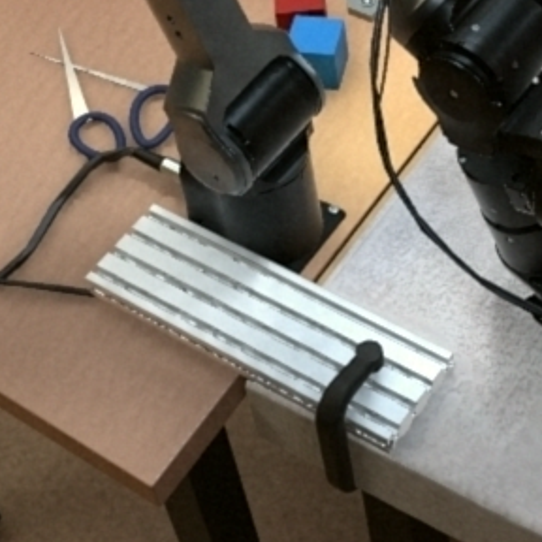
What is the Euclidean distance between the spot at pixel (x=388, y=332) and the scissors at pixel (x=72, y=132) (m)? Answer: approx. 0.33 m
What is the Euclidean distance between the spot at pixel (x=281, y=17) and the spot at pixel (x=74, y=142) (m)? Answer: approx. 0.19 m
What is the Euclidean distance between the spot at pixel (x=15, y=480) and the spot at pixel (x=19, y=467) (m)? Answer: approx. 0.02 m
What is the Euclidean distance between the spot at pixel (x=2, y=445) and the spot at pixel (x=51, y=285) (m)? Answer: approx. 0.87 m
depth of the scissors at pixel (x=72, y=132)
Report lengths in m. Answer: approx. 1.20 m
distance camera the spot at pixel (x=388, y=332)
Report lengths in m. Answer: approx. 1.03 m
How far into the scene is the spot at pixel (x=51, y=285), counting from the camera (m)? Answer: approx. 1.11 m
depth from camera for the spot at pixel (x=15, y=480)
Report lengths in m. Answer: approx. 1.89 m
